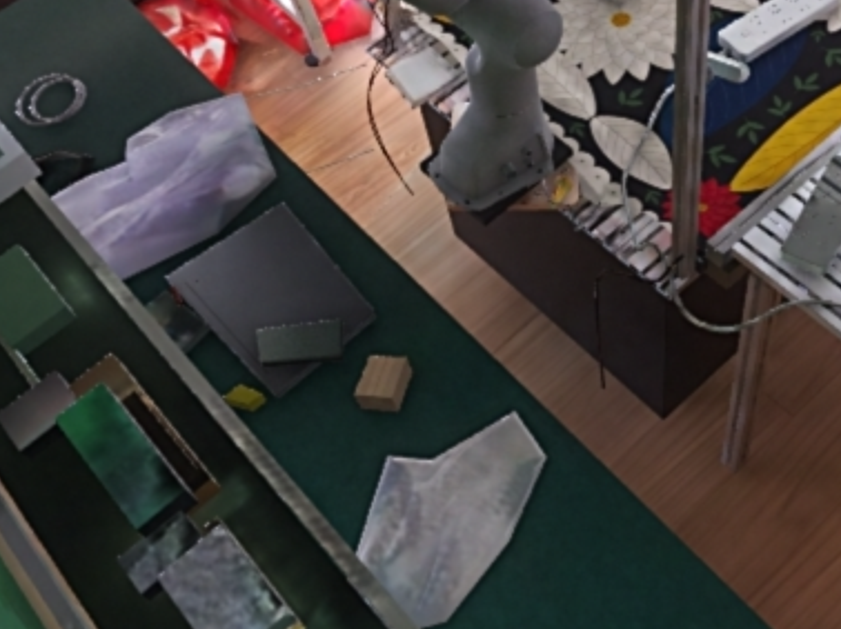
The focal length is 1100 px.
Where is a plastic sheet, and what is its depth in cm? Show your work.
Pixel: (408, 552)
Opposite edges: (387, 457), (502, 547)
Size in pixels = √((502 - 387)² + (547 - 457)²) = 146 px
Real size ≈ 22.1 cm
Distance = focal length · real size / size in pixels = 1100 · 22.1 / 146 = 166.5 cm
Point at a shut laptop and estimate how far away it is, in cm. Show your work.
Pixel: (301, 281)
Opposite edges: (222, 338), (324, 252)
Size in pixels = √((324 - 222)² + (338 - 252)²) = 133 px
Real size ≈ 21.9 cm
Distance = focal length · real size / size in pixels = 1100 · 21.9 / 133 = 181.1 cm
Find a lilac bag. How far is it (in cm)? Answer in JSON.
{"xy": [185, 185], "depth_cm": 193.4}
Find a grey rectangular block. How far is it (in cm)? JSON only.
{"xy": [830, 216], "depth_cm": 164.8}
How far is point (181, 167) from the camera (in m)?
1.96
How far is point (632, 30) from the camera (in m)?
2.03
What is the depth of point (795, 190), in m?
1.71
